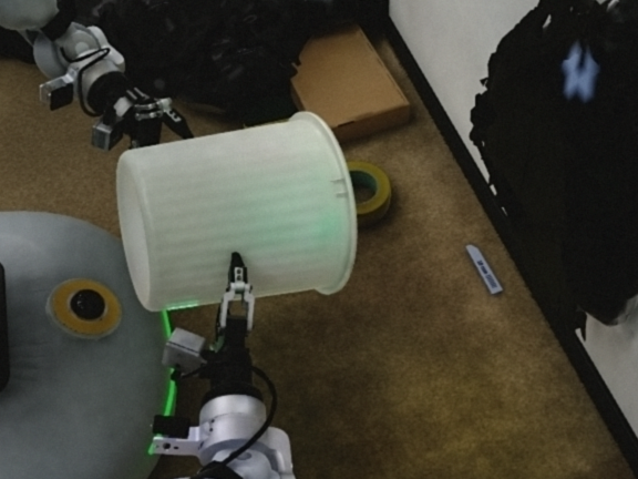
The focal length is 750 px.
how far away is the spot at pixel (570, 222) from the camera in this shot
0.842 meters.

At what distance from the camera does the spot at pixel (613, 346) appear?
1.045 meters.

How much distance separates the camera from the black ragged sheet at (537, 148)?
0.902 meters.

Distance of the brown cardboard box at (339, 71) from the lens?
1.526 meters.

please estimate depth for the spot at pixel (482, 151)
1.132 meters.

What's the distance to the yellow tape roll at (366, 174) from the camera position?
1.388 meters.

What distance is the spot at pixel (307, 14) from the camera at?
1.565 meters.

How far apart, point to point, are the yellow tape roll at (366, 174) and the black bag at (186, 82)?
0.426 meters.

